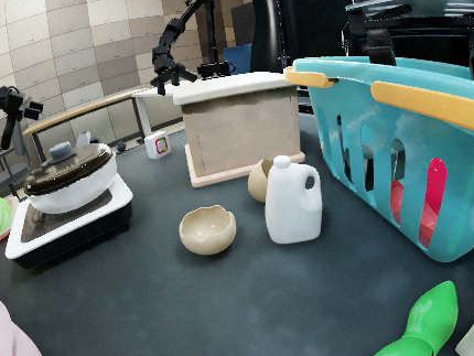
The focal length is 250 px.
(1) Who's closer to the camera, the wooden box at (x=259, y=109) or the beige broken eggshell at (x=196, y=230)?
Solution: The beige broken eggshell.
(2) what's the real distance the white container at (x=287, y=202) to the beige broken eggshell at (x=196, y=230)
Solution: Approximately 0.09m.
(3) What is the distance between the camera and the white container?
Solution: Approximately 0.17m.
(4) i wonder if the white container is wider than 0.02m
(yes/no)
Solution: Yes.
